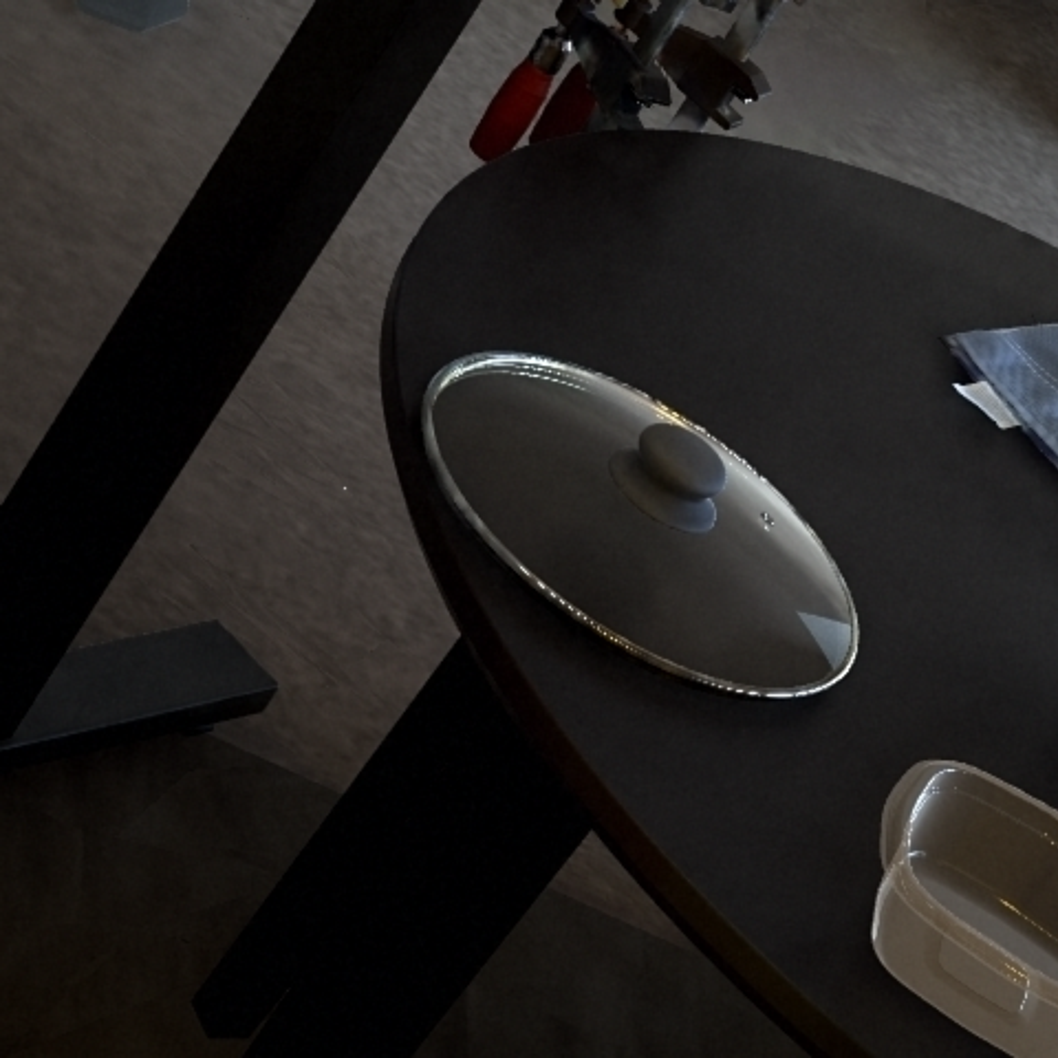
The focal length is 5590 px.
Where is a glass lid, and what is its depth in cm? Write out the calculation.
Position in the image: (699, 516)
Edges: (428, 388), (848, 668)
Size in the image = √((848 − 428)² + (668 − 388)²) = 505 px
Actual size ≈ 26.8 cm
Distance = focal length × actual size ÷ size in the image = 5590 × 26.8 ÷ 505 = 296.7 cm
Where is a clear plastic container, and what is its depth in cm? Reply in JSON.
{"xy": [973, 918], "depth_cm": 286.3}
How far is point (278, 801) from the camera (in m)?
4.030
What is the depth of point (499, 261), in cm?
315.0
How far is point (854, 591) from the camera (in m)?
3.075
